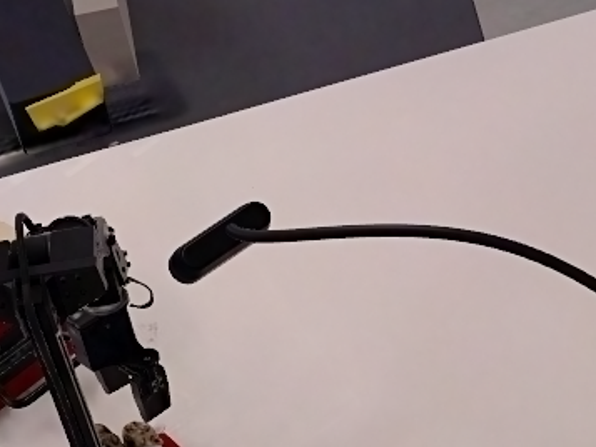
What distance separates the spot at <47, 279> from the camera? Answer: Roughly 358 centimeters
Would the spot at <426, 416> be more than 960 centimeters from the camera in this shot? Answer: No
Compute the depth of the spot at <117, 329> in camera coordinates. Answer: Roughly 390 centimeters
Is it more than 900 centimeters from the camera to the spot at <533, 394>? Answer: No
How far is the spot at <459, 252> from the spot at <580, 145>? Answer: Roughly 17 centimeters
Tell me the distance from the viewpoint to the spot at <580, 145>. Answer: Roughly 424 centimeters
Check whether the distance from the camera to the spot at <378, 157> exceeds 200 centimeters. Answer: Yes
